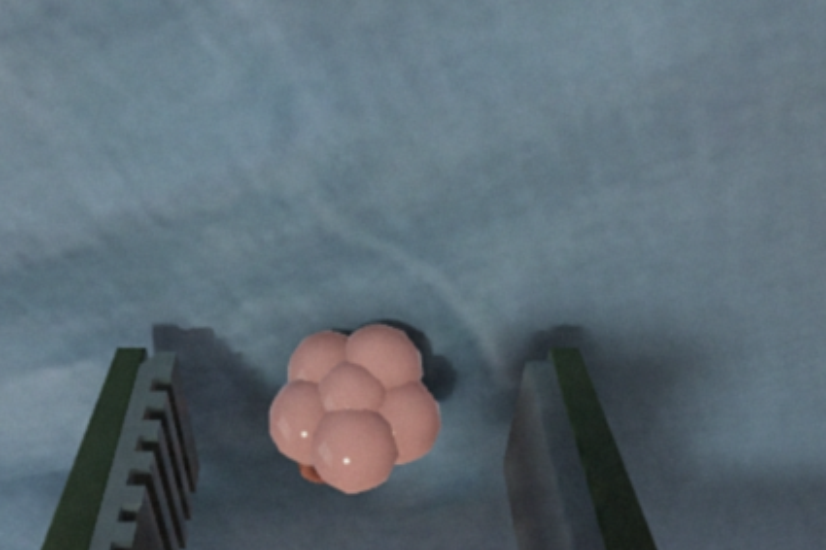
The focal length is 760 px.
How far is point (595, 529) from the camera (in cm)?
7.4
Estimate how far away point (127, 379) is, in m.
0.088
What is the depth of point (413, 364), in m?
0.094
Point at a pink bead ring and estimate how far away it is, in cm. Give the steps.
Position in the image: (335, 399)
Edge pixels: (322, 330), (378, 485)
Apparent size = √((378 − 322)² + (485 − 330)²) = 165 px
True size ≈ 2.1 cm
Distance = focal length × true size / apparent size = 760 × 2.1 / 165 = 9.7 cm
